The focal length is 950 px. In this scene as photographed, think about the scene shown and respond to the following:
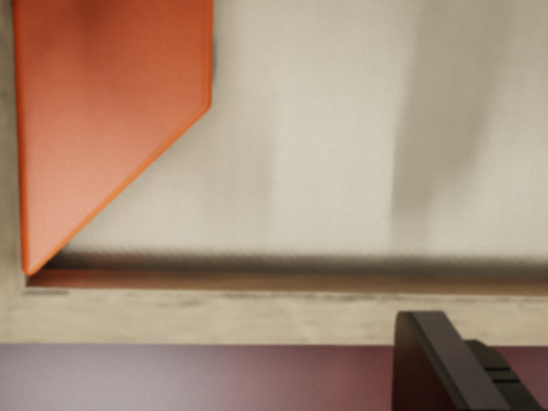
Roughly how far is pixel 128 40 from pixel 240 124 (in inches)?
1.09

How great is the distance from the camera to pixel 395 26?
17.1 cm

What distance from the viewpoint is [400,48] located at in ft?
0.566

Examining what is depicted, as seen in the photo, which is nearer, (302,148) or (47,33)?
(47,33)

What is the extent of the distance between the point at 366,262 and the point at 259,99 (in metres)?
0.039

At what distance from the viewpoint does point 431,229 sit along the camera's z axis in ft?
0.606

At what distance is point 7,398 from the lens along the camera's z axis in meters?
0.195

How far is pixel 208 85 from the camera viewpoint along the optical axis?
0.163 meters

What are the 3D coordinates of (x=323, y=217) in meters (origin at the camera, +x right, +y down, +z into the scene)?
(0.009, 0.002, 0.182)

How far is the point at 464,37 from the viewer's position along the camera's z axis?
17.3cm

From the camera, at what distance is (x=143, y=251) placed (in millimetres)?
182

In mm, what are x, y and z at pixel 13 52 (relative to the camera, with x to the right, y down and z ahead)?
(-44, -26, 159)

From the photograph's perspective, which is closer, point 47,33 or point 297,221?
point 47,33

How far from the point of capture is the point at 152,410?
7.82 inches

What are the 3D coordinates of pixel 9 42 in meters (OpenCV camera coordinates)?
(-0.045, -0.028, 0.158)

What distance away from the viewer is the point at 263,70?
0.172 m

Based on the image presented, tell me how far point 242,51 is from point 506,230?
0.062 metres

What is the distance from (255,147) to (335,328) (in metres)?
0.038

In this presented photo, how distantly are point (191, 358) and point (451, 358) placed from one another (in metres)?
0.076

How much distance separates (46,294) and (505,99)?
93 millimetres
